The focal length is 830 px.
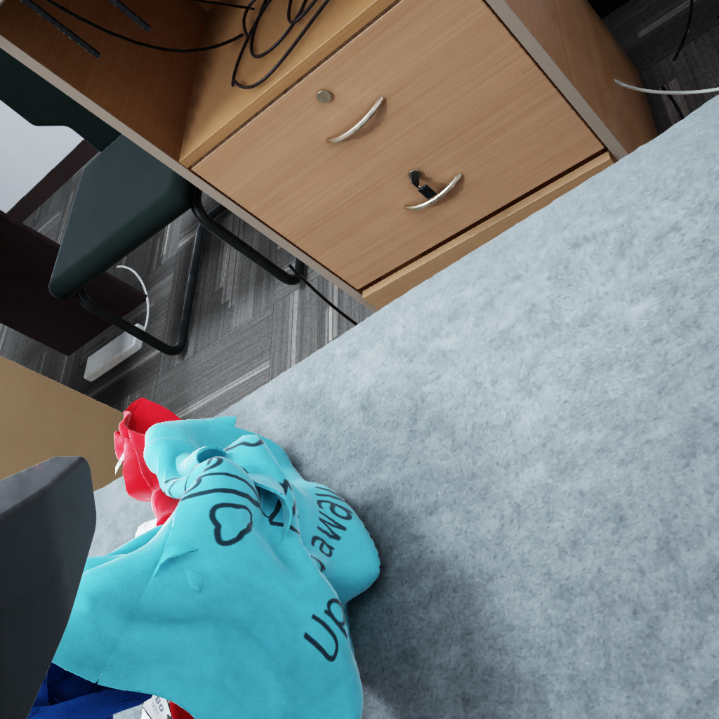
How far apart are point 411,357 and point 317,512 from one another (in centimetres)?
12.4

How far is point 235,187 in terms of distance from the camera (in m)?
1.321

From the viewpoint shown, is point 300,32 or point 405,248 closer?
point 300,32

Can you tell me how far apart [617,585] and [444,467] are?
0.424ft

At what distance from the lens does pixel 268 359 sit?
208.3 cm

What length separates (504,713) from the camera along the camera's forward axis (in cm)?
38.5

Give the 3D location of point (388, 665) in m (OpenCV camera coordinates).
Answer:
(0.016, 0.164, 0.442)

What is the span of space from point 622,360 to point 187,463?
239 mm

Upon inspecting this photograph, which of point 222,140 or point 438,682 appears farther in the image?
point 222,140

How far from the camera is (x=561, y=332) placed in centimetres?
46.2

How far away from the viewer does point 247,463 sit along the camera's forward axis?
45.3cm

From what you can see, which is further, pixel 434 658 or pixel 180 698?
pixel 434 658

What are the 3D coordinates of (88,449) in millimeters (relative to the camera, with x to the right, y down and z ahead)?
(-629, 207, 1918)

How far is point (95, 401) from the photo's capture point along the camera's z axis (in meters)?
1.988

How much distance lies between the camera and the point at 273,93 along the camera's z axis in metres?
1.177

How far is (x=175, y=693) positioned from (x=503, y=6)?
969 millimetres

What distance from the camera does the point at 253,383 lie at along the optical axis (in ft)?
6.822
